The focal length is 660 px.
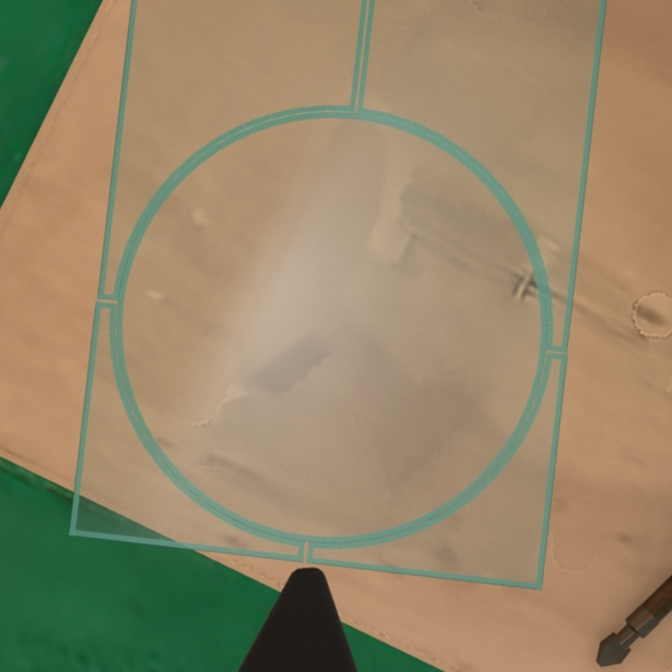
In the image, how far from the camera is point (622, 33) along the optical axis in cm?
27.9

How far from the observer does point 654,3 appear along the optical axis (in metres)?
0.279

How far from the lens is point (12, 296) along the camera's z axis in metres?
0.280

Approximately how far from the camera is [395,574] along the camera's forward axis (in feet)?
0.914

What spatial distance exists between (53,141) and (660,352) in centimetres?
27.4

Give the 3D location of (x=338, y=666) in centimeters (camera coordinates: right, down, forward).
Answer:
(0.0, 3.8, 7.4)

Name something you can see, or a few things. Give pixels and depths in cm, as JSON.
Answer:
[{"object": "clear glass disc", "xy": [302, 321], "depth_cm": 27.7}, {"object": "clear glass offcut", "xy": [505, 537], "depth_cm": 27.6}, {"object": "dark brown glass cutter", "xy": [654, 615], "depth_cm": 26.8}]

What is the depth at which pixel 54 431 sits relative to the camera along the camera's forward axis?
28.0 centimetres

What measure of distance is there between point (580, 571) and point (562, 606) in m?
0.017

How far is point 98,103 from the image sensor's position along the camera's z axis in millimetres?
280

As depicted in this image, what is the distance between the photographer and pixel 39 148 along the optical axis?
0.920ft

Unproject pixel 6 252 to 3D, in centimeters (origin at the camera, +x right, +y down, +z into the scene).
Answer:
(-14.1, -3.6, 28.0)

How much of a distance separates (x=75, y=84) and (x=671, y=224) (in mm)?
261

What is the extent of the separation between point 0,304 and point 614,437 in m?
0.267

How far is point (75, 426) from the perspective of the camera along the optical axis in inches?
11.02
